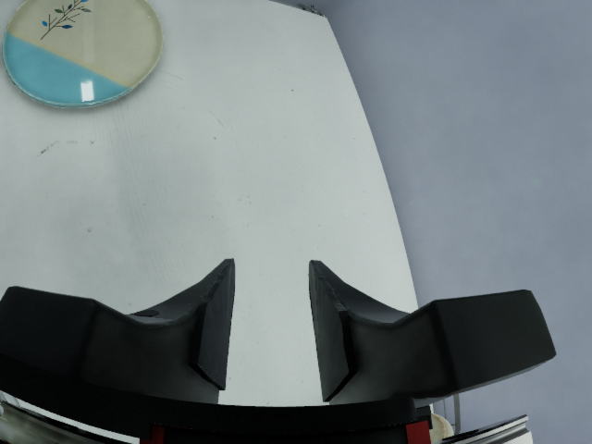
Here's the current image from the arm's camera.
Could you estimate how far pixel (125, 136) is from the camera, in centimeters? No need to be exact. About 29 cm.
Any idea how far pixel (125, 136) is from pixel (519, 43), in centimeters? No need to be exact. About 61 cm.
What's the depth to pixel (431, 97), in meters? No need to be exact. About 0.51 m.
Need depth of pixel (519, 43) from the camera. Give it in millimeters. About 353 mm.
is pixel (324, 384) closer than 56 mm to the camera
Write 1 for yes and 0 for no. 0
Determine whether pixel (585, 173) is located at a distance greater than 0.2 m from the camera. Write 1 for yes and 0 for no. 1
